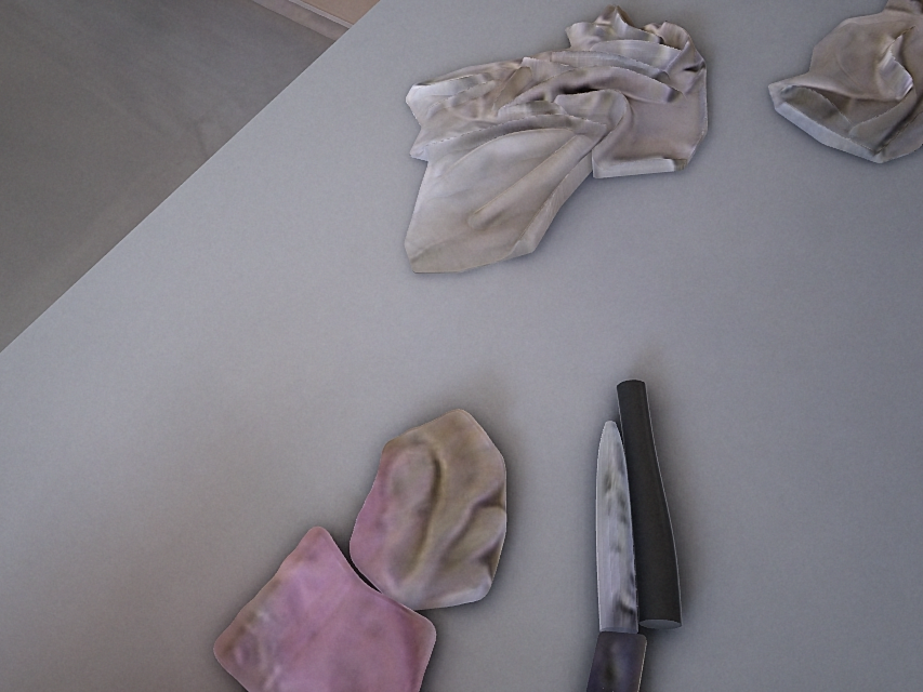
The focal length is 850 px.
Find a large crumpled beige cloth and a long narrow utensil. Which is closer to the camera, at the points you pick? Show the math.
Large crumpled beige cloth: at (483, 121), depth: about 67.6 cm
Long narrow utensil: at (612, 537), depth: about 47.6 cm
Compare the depths: 47.6 < 67.6
Closer: long narrow utensil
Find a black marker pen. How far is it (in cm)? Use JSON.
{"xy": [660, 548], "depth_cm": 46.4}
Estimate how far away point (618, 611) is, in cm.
45.6
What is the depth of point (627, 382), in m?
0.52
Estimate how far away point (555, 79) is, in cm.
65.7
